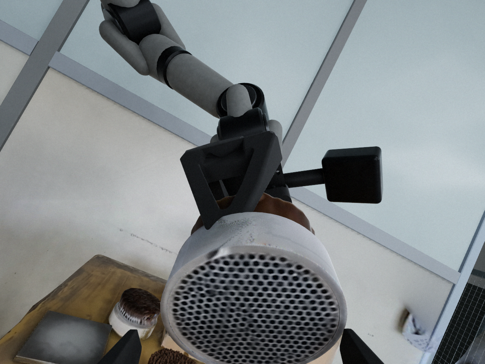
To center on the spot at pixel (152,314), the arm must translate left.
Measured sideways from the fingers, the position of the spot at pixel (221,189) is 15 mm left.
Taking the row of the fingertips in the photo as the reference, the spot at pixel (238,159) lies above it.
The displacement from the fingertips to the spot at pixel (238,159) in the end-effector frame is 2 mm left, 56 mm up and 79 mm forward.
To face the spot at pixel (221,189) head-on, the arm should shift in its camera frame up.
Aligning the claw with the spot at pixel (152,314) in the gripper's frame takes 161 mm left and 293 mm down.
